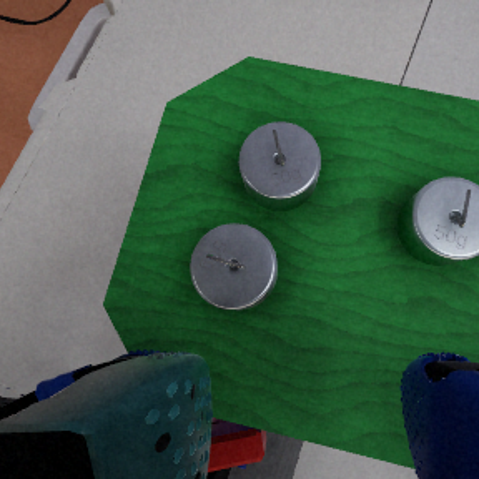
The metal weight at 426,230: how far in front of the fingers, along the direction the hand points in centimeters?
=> 3.4
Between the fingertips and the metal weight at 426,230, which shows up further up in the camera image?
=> the metal weight at 426,230
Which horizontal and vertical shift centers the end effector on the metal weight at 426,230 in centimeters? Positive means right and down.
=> 3.6, -2.6
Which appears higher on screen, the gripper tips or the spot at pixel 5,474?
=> the gripper tips
